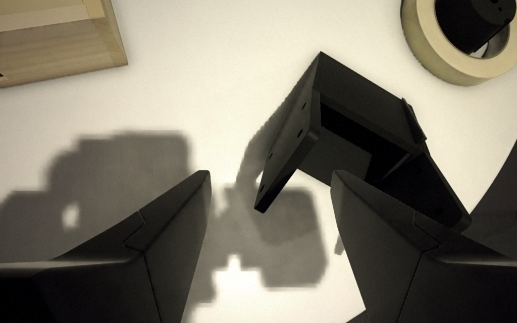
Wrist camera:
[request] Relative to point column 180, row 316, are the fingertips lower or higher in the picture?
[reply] The fingertips are higher in the picture.
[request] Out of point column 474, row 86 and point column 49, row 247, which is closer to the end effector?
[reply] It's point column 49, row 247 that's closer.
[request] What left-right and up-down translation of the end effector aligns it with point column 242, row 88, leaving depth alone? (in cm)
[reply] Approximately 1.7 cm to the left and 0.7 cm up.
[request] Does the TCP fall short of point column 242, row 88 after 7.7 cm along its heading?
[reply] yes
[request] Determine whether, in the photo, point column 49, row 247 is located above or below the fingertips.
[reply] In the photo, point column 49, row 247 is below the fingertips.
